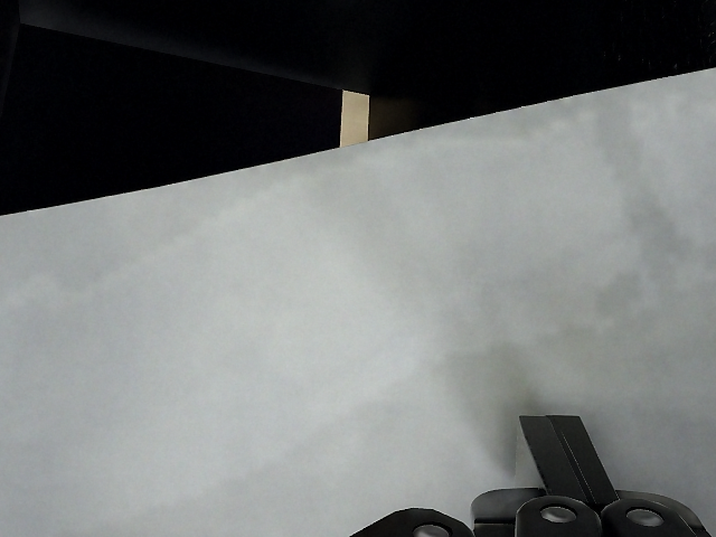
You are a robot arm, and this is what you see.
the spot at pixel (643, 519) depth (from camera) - 4.7 inches
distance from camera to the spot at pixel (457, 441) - 7.2 inches
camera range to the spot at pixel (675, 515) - 4.8 inches
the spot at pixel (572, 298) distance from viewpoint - 7.2 inches
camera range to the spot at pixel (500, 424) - 7.1 inches
